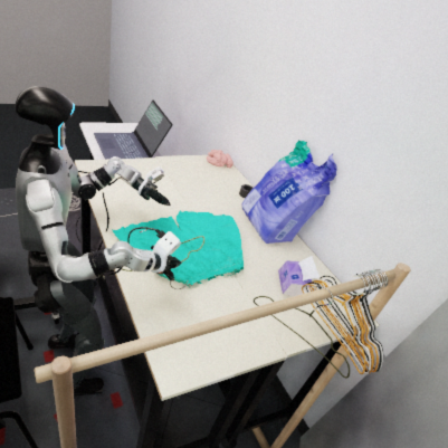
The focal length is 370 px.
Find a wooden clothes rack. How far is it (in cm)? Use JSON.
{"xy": [67, 431], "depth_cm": 69.8}
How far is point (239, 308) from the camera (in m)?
1.176
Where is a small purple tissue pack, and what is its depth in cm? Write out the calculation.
Location: (293, 279)
Edge pixels: (279, 280), (318, 273)
Apparent span = √((318 - 279)² + (280 - 273)²) = 40 px
True span ≈ 13.3 cm
Distance = focal length · true span / apparent span = 370 · 13.3 / 40 = 123.0 cm
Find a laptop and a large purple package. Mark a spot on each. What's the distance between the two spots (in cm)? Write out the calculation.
Laptop: pixel (131, 145), depth ≈ 223.4 cm
Large purple package: pixel (294, 196), depth ≈ 136.8 cm
Offset across the image ≈ 87.1 cm
Depth offset = 223.4 - 136.8 = 86.6 cm
Total distance = √(offset across the image² + depth offset²) = √(87.1² + 86.6²) = 122.8 cm
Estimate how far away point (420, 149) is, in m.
1.032
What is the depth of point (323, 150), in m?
1.359
